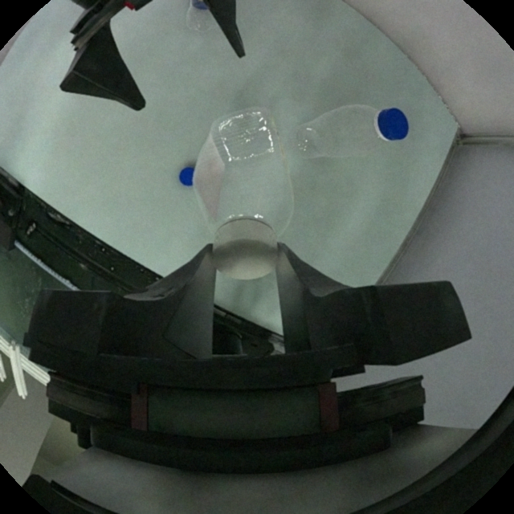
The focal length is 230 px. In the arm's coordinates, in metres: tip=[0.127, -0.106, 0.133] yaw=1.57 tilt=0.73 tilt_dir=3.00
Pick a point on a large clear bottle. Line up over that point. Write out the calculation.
Large clear bottle: pixel (246, 153)
Spot straight below the gripper: (235, 219)
Offset right in the image ≈ 0.006 m
Offset up in the image ≈ 0.059 m
Image right, in the arm's axes = (cos(yaw), sin(yaw)) = (cos(1.57), sin(1.57)) = (0.001, 1.000)
Image up, in the arm's axes = (-sin(yaw), cos(yaw)) = (-1.000, 0.001)
Move = offset right × image right + offset up × image up = 0.006 × (0.001, 1.000) + 0.059 × (-1.000, 0.001) = (-0.059, 0.006) m
New position = tip + move = (0.127, -0.106) + (-0.059, 0.006) = (0.068, -0.100) m
Distance to move = √((-0.059)² + 0.006²) = 0.059 m
Already lined up (within 0.02 m)? 0.059 ≥ 0.02, so no
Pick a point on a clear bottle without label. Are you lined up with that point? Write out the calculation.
Clear bottle without label: pixel (340, 138)
Spot straight below the gripper: (235, 219)
Offset right in the image ≈ 0.110 m
Offset up in the image ≈ 0.088 m
Image right, in the arm's axes = (cos(yaw), sin(yaw)) = (cos(1.57), sin(1.57)) = (0.001, 1.000)
Image up, in the arm's axes = (-sin(yaw), cos(yaw)) = (-1.000, 0.001)
Move = offset right × image right + offset up × image up = 0.110 × (0.001, 1.000) + 0.088 × (-1.000, 0.001) = (-0.088, 0.110) m
New position = tip + move = (0.127, -0.106) + (-0.088, 0.110) = (0.039, 0.004) m
Distance to move = √((-0.088)² + 0.110²) = 0.141 m
Lined up (within 0.02 m)? 0.141 ≥ 0.02, so no
